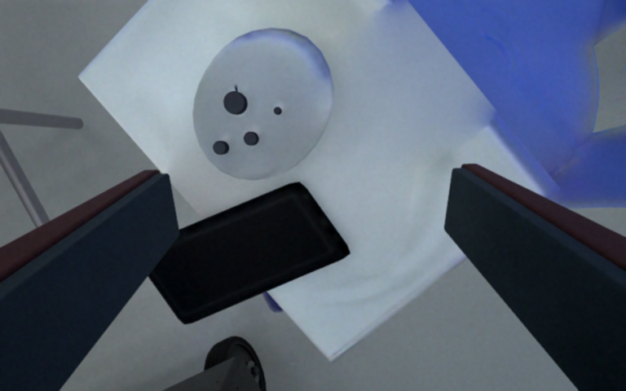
(1) am i right that pixel (x=143, y=212) is further from camera than the black phone at (x=222, y=252)
True or false?
Solution: false
(2) Report the depth difference of pixel (x=403, y=84) with respect to pixel (x=135, y=236). (Unit: inches) Just the number.
Solution: 5.8
(3) Is pixel (x=288, y=175) more distant from the camera than 20 in? True or false?
Solution: false
(4) What distance is pixel (x=450, y=254) from the camera at, in inches? Just the number.
Solution: 9.3
(5) distance from camera to pixel (x=237, y=61), in inches? Just the number.
Solution: 7.1
(6) Q: distance between pixel (x=143, y=212) and the black phone at (x=222, y=252), in inches? Just the number.
Solution: 6.5
